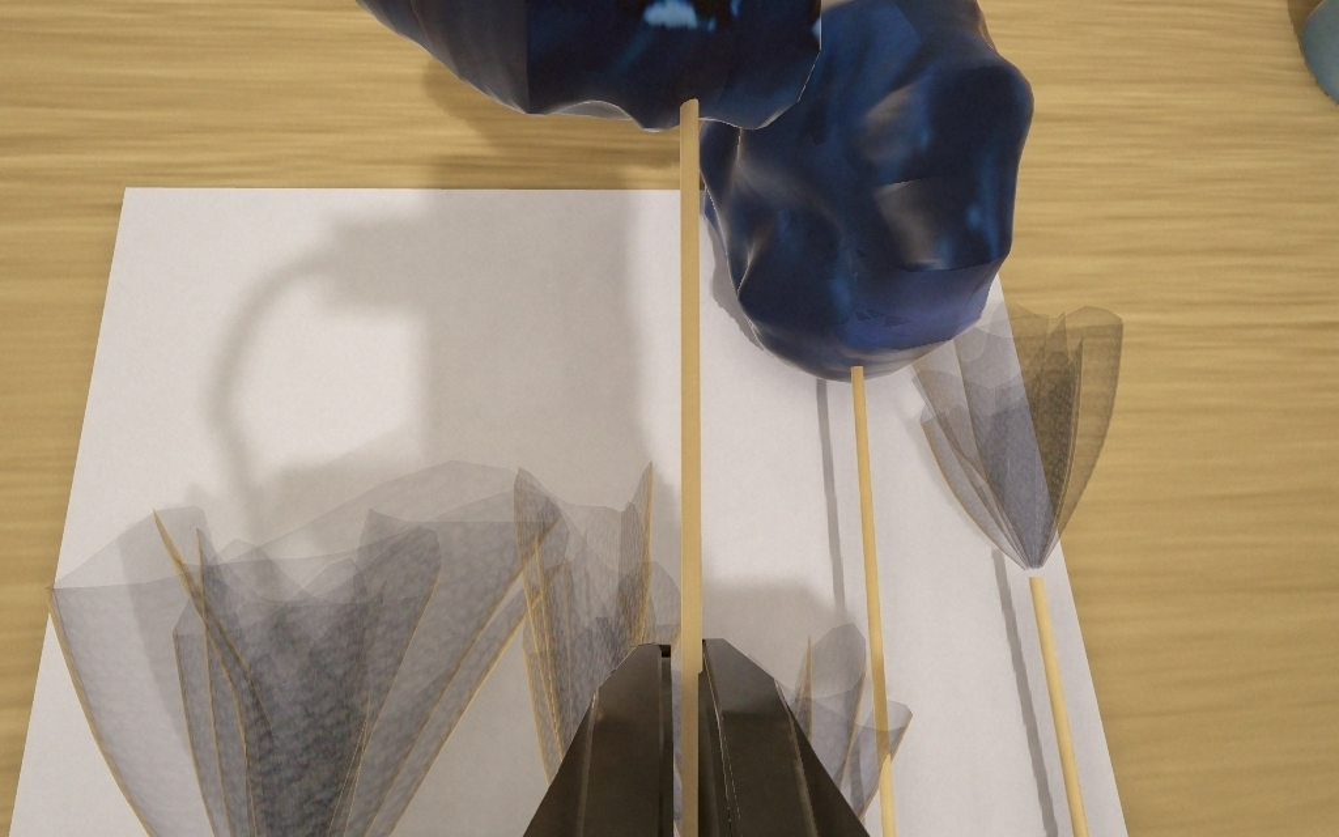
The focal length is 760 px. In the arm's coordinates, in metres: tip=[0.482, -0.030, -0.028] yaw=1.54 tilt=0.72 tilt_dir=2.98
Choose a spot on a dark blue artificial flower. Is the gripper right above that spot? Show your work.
Dark blue artificial flower: at (870, 140)
Spot straight below the gripper: (662, 658)
Offset right in the picture ≈ 0.031 m
Offset up in the picture ≈ 0.085 m
Picture right, in the arm's axes = (cos(yaw), sin(yaw)) = (cos(1.54), sin(1.54)) = (0.031, 1.000)
Picture up, in the arm's axes = (-sin(yaw), cos(yaw)) = (-1.000, 0.031)
Move = offset right × picture right + offset up × picture up = 0.031 × (0.031, 1.000) + 0.085 × (-1.000, 0.031) = (-0.084, 0.034) m
Target = tip + move = (0.482, -0.030) + (-0.084, 0.034) = (0.398, 0.004) m
Distance to move = √((-0.084)² + 0.034²) = 0.091 m
Lined up (within 0.02 m)? 0.091 ≥ 0.02, so no
